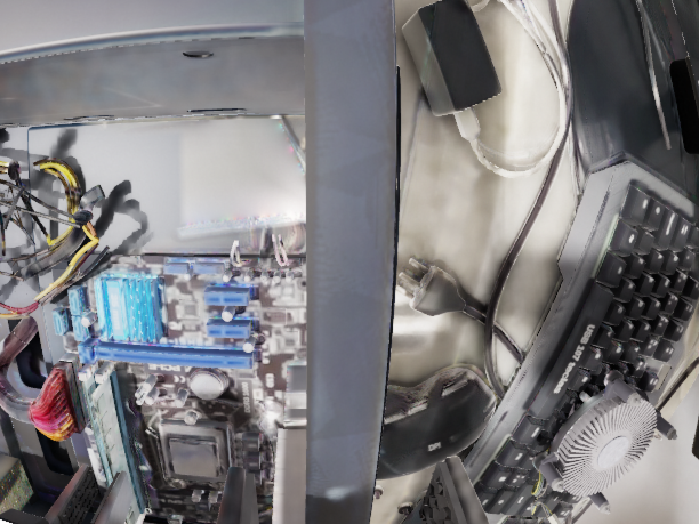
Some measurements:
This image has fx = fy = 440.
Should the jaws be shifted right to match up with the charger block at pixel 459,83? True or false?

True

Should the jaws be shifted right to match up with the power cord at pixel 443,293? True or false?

True

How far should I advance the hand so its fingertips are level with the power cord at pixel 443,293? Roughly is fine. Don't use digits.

Seventeen centimetres

